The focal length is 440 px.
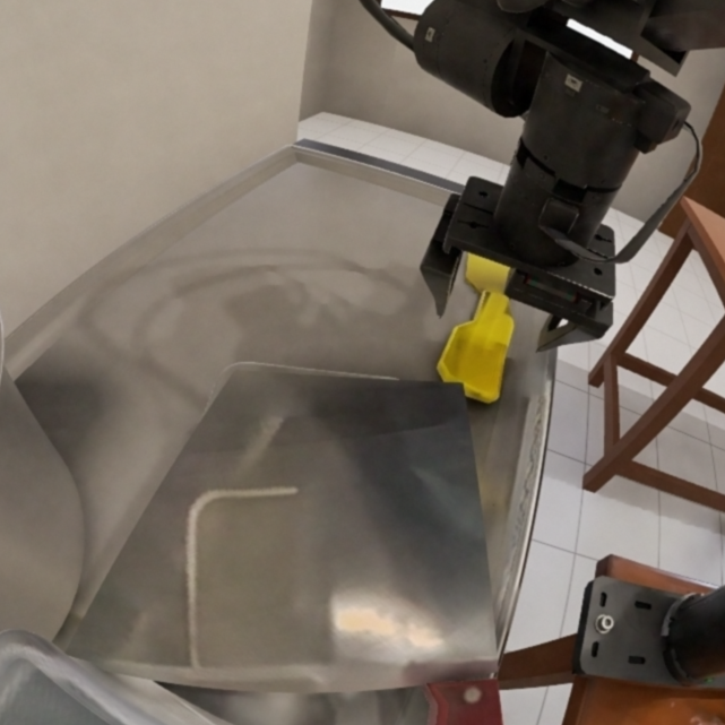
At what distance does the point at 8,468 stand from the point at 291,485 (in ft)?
0.378

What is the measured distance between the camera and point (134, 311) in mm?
308

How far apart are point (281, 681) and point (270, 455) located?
95 mm

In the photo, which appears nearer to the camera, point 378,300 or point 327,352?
point 327,352

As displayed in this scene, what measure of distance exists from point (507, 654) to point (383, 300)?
1.445 ft

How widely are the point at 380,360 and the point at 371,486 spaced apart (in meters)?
0.143

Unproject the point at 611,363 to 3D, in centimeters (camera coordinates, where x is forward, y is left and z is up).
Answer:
(125.1, -80.0, -1.4)

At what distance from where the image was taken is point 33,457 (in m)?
0.146

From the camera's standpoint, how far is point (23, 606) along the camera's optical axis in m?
0.122

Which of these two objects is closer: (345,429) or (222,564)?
(222,564)

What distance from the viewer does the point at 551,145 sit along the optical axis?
0.527 ft

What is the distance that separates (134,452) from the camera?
233 mm

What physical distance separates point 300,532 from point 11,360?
0.834 ft

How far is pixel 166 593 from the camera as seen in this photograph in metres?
0.136

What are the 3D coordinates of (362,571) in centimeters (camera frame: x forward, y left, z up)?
(15.6, 0.0, -8.1)

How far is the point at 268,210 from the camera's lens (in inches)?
16.97

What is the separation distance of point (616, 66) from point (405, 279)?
265mm

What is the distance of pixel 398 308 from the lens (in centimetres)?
35.4

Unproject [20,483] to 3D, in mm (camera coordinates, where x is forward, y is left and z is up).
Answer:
(130, 132, -49)

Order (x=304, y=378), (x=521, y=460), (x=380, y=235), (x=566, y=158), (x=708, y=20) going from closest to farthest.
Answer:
(x=708, y=20) → (x=566, y=158) → (x=304, y=378) → (x=521, y=460) → (x=380, y=235)

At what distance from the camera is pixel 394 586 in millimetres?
153

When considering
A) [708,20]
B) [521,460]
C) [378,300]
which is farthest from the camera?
[378,300]

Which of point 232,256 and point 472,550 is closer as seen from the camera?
point 472,550
